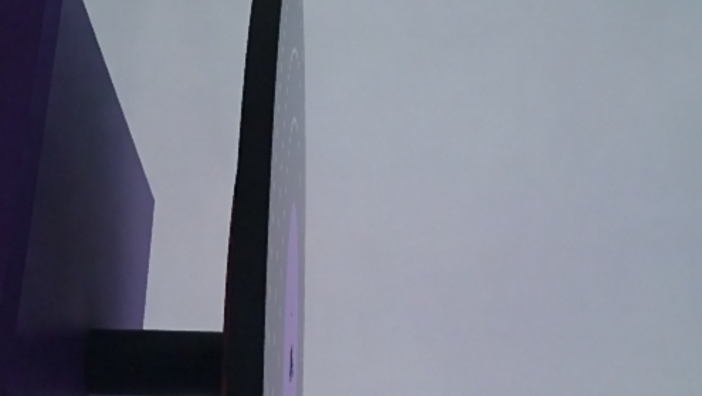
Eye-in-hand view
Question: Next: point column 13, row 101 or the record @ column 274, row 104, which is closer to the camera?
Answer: The record @ column 274, row 104

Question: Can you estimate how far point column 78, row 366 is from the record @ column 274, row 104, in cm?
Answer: 7.6 cm

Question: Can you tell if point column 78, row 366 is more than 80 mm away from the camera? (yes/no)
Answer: Yes

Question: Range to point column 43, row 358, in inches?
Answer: 6.4 in

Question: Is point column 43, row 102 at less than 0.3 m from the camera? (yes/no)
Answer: Yes

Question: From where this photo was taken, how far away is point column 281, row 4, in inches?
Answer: 5.7 in

